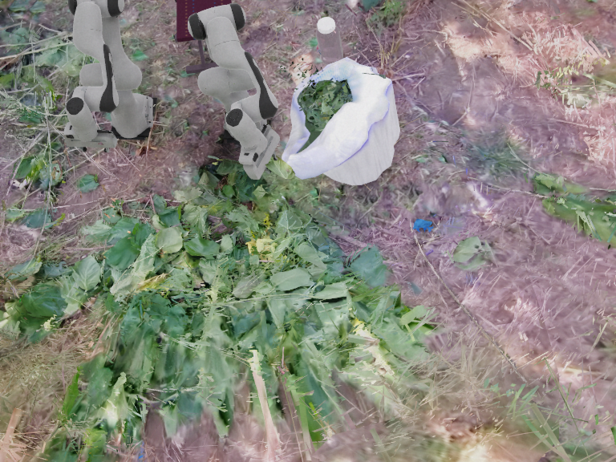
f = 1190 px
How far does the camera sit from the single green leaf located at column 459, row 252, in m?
It's 4.59 meters away.
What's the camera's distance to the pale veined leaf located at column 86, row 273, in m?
Maybe 4.69 meters.
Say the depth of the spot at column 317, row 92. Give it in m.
The camera is 4.63 meters from the spot at column 317, row 92.
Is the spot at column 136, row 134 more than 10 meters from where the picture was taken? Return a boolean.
false
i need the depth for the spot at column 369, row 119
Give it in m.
4.46 meters, roughly.
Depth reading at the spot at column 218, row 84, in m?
Around 4.71 meters.
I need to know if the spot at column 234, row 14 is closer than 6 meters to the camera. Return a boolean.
true
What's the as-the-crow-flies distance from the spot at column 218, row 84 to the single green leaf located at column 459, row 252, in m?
1.15 meters or so.
